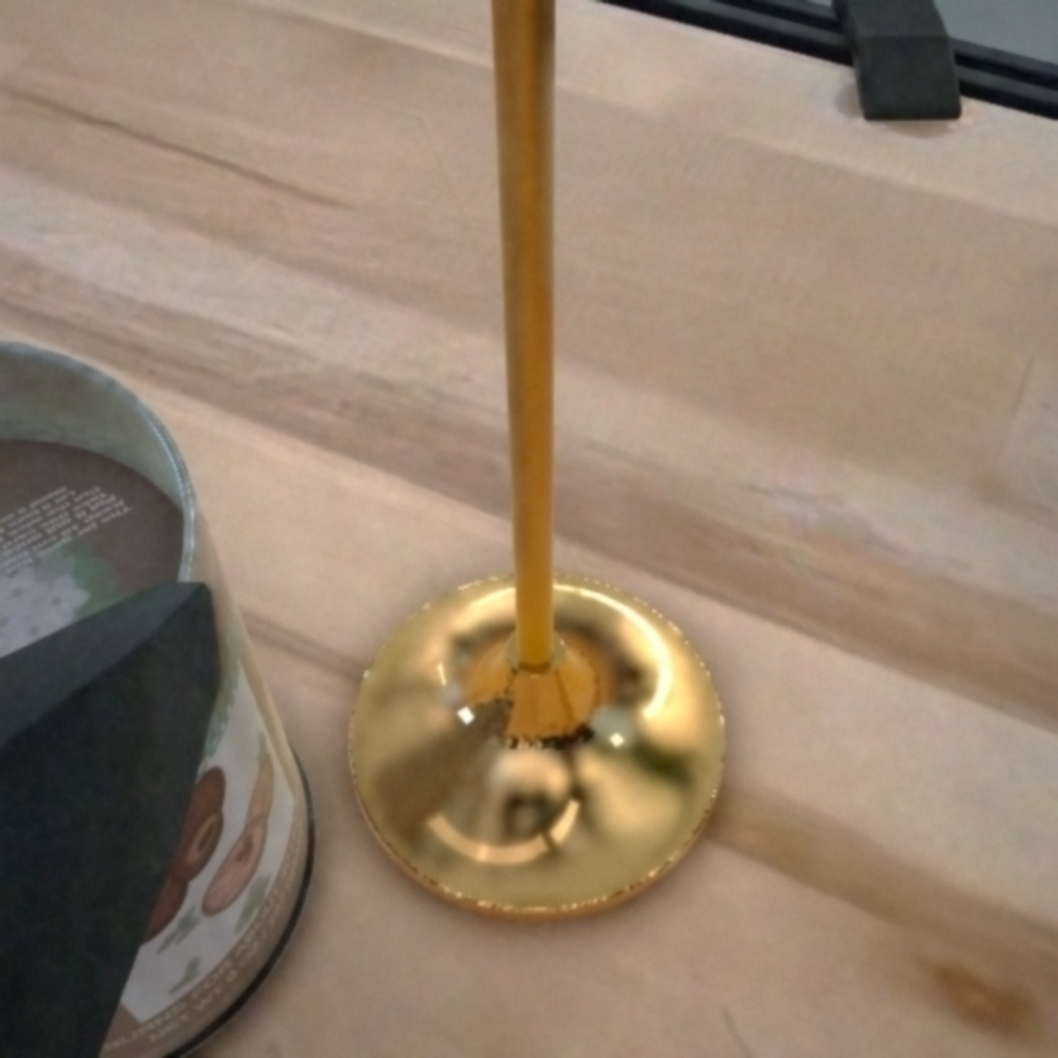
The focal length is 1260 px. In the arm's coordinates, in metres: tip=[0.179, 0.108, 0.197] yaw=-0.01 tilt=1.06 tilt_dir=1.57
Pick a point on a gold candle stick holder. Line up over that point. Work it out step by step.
Gold candle stick holder: at (501, 734)
Where the gripper would land: (615, 1013)
Gap right in the picture ≈ -0.019 m
Gap up in the picture ≈ 0.040 m
Picture right, in the arm's axes = (cos(yaw), sin(yaw)) = (cos(-0.01), sin(-0.01)) = (1.000, -0.010)
Picture up, in the arm's axes = (-sin(yaw), cos(yaw)) = (0.010, 1.000)
Move = gap right * picture right + gap up * picture up = -0.019 * (1.000, -0.010) + 0.040 * (0.010, 1.000) = (-0.019, 0.040) m
New position = tip + move = (0.179, 0.108) + (-0.019, 0.040) = (0.160, 0.148) m
Length of the move = sqrt((-0.019)^2 + 0.040^2) = 0.044 m
Already lined up (within 0.02 m)? 0.044 >= 0.02, so no
